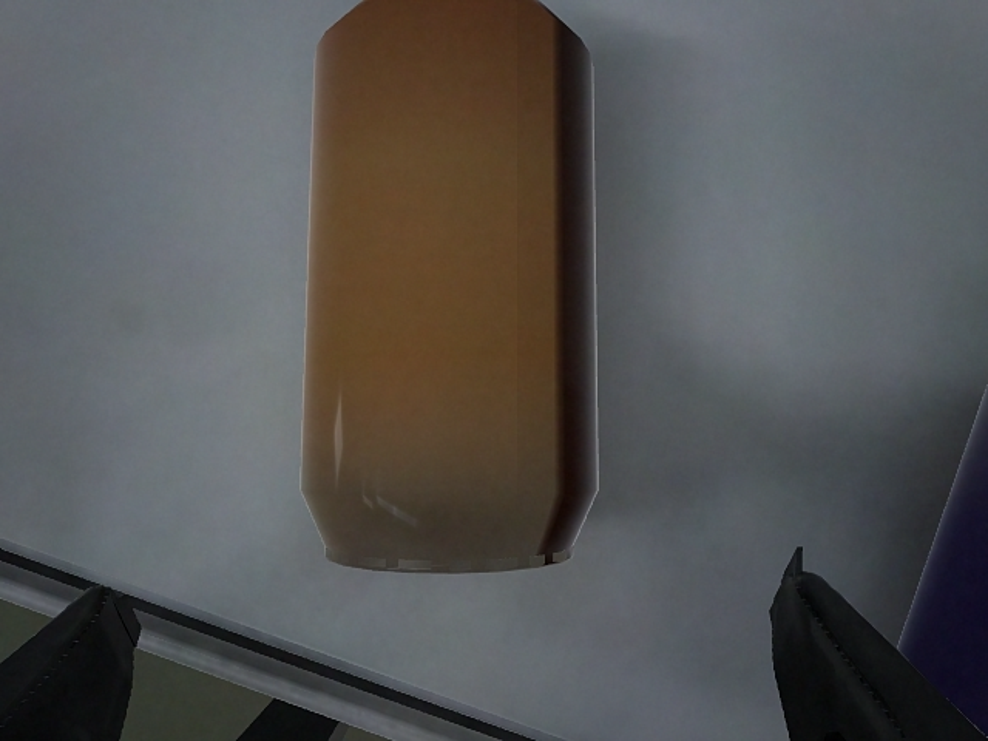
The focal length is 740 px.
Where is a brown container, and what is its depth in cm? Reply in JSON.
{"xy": [454, 312], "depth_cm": 13.5}
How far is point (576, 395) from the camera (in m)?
0.146
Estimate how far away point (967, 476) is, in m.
0.173
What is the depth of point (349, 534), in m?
0.140
